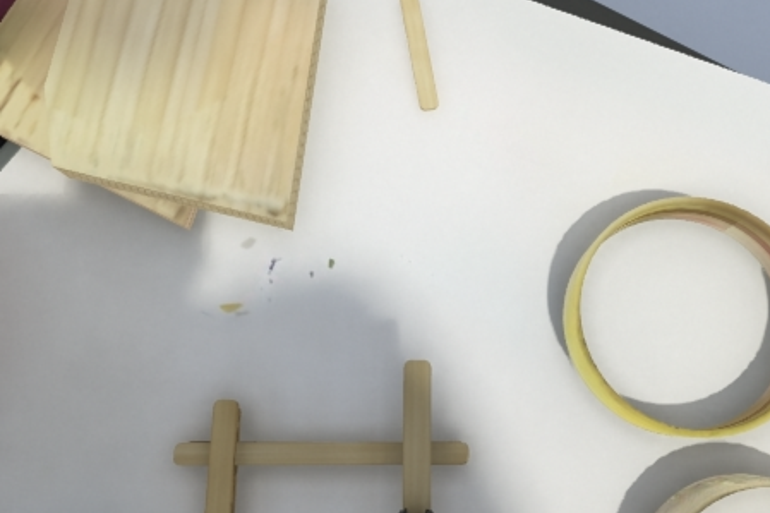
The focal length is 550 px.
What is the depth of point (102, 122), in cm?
22.5
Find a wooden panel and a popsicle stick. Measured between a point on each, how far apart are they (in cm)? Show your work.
Wooden panel: pixel (167, 47), depth ≈ 23.1 cm
Popsicle stick: pixel (369, 450), depth ≈ 21.3 cm
Offset across the image ≈ 18.7 cm
Depth offset = 23.1 − 21.3 = 1.8 cm
Total distance = √(offset across the image² + depth offset²) = √(18.7² + 1.8²) = 18.8 cm
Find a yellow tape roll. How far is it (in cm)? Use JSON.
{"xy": [714, 215], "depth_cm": 22.7}
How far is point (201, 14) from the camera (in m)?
0.234
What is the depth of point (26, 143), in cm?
23.5
